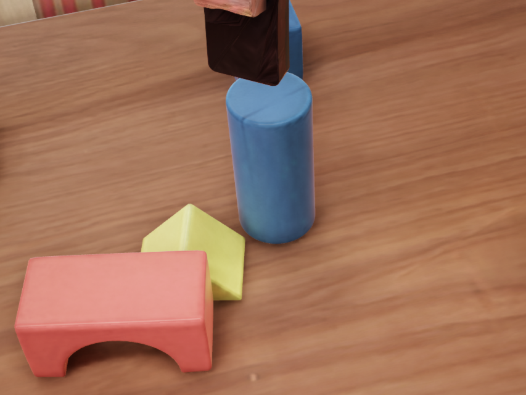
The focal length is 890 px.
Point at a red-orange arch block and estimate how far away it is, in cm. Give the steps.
Pixel: (111, 305)
Edges: (16, 317), (213, 310)
Span in the image = sqrt((213 - 16)**2 + (317 - 310)**2) = 197 px
Actual span ~ 6.2 cm
Depth = focal length * actual span / span in the image = 890 * 6.2 / 197 = 28.0 cm
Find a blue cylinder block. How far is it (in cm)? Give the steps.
Pixel: (267, 137)
Edges: (232, 164), (313, 154)
Span in the image = sqrt((313 - 232)**2 + (164 - 154)**2) = 82 px
Actual span ~ 2.9 cm
Depth = focal length * actual span / span in the image = 890 * 2.9 / 82 = 31.5 cm
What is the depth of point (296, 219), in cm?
33.0
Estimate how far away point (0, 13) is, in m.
0.461
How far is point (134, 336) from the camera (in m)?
0.284
